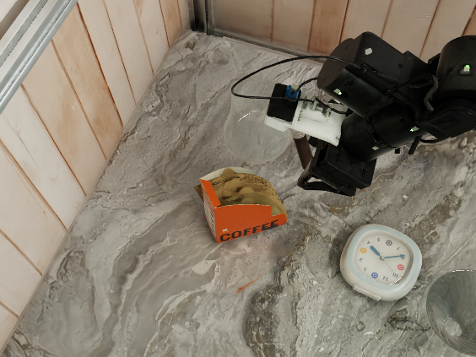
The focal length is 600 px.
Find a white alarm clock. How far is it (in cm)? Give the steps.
Position in the image: (375, 269)
Edge pixels: (345, 244), (415, 280)
Span in the image = √((415 - 345)² + (280 - 244)²) = 79 px
Actual span ≈ 10.4 cm
Depth = focal length × actual span / span in the image = 600 × 10.4 / 79 = 79.0 cm
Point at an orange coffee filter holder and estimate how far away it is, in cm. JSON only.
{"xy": [235, 227], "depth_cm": 86.0}
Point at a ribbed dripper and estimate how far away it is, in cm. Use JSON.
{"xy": [466, 289], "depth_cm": 77.6}
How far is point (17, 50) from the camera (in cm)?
60.2
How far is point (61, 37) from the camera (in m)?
0.759
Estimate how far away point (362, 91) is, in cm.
59.3
